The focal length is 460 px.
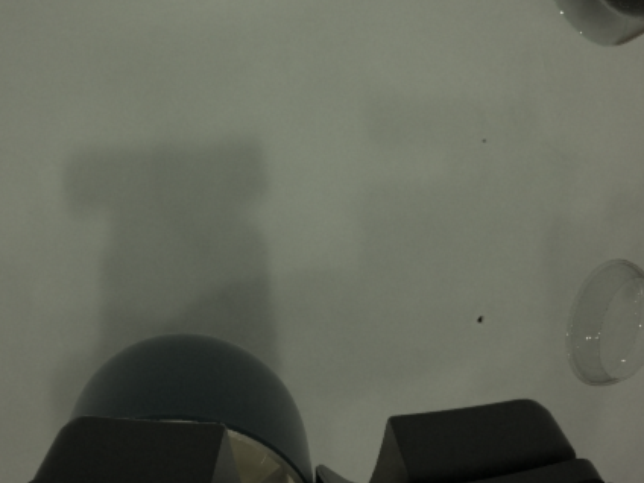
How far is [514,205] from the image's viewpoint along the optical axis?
0.269 metres

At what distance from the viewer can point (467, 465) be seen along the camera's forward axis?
4.1cm

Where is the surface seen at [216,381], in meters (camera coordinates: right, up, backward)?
(-0.032, -0.043, -0.135)

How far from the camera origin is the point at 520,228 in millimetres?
271

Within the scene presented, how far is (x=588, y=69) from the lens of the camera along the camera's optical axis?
0.282 metres

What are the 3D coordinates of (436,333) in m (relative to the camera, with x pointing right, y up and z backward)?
(0.067, -0.054, -0.261)

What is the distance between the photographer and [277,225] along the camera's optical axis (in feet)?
0.772

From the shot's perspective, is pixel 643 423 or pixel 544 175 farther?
pixel 643 423

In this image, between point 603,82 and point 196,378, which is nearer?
point 196,378

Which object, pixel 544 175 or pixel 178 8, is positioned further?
pixel 544 175

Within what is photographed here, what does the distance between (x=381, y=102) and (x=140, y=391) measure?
19.2 cm

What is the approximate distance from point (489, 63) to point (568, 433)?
0.888 feet

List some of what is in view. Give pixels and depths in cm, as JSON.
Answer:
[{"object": "clear lid", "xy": [606, 337], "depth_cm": 29.6}]

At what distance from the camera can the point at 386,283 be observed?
0.826 feet

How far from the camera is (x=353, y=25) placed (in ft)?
0.782

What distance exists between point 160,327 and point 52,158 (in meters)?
0.104

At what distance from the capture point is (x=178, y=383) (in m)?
0.128

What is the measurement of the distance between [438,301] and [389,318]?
0.102 feet
